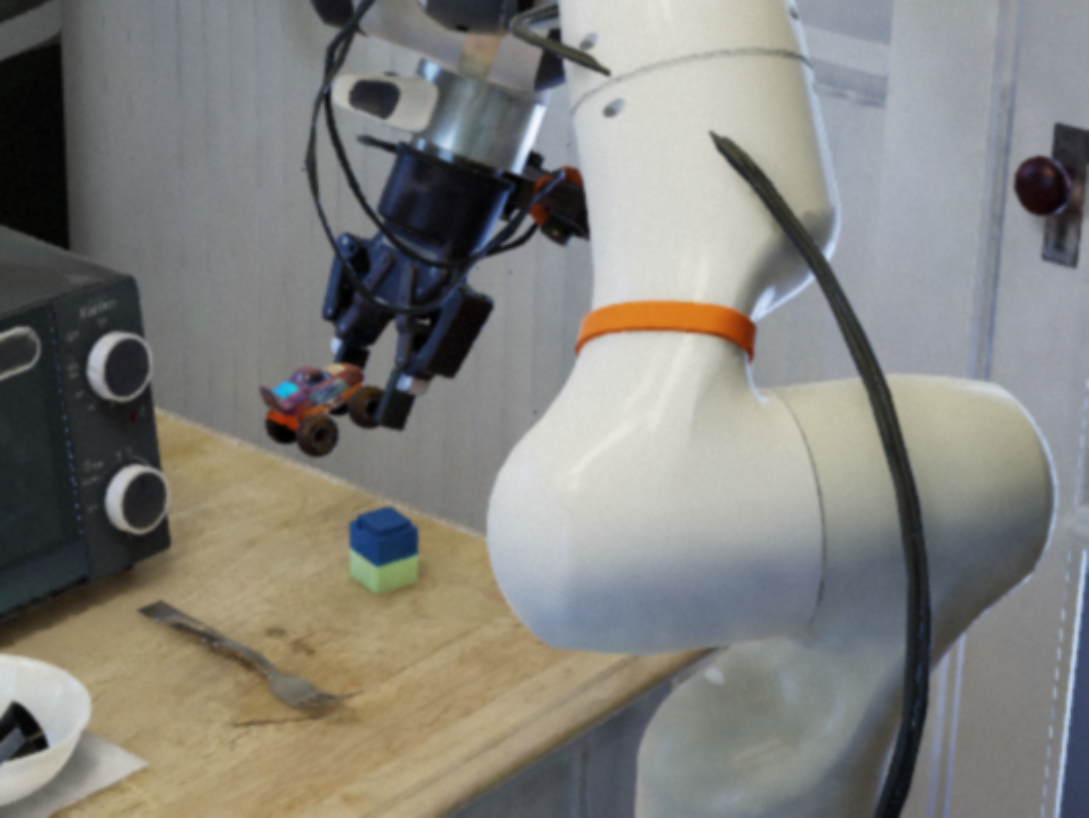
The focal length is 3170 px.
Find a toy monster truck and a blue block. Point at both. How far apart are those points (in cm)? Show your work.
Toy monster truck: at (288, 410), depth ≈ 200.1 cm
Blue block: at (383, 533), depth ≈ 200.9 cm
Difference across the image ≈ 9.8 cm
Depth difference = 200.9 - 200.1 = 0.8 cm
Total distance = √(difference across the image² + depth difference²) = √(9.8² + 0.8²) = 9.8 cm
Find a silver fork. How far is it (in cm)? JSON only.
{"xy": [307, 697], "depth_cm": 189.6}
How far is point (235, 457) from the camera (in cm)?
220.5
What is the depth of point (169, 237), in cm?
372.1
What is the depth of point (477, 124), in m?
1.980
